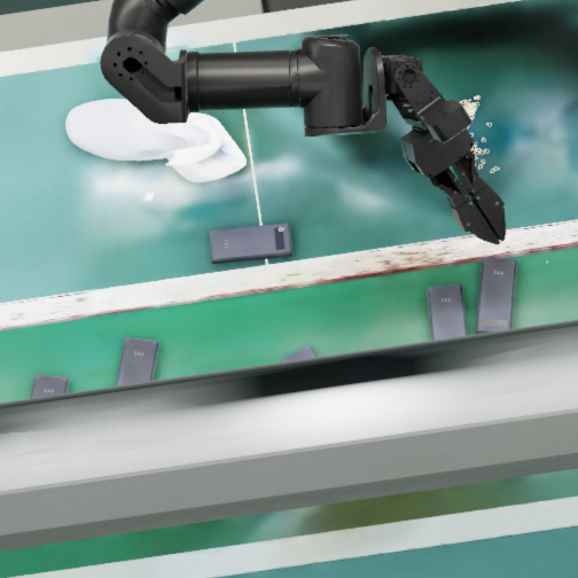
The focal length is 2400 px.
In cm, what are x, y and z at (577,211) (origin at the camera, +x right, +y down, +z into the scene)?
(39.9, -10.7, 333.2)

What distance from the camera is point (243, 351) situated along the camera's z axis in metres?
3.284

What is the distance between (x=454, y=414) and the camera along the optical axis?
2425 mm

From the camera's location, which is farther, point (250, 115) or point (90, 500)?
point (250, 115)

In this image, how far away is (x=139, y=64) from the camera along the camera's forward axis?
3.048 m

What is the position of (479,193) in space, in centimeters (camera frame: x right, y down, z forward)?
(25.1, -12.6, 316.4)

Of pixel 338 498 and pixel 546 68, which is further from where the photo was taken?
pixel 546 68

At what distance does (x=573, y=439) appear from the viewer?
219.4 cm

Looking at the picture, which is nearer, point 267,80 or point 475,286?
point 267,80

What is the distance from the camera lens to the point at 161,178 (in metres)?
3.387

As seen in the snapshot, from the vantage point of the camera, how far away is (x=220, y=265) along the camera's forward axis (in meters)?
3.332

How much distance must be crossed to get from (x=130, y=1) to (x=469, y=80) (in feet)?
1.947

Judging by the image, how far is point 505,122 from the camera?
339.0cm

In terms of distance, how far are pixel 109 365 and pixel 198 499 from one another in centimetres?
111.1

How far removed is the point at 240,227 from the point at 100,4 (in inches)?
44.24

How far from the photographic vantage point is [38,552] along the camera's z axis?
10.479ft

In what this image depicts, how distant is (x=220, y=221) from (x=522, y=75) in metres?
0.480
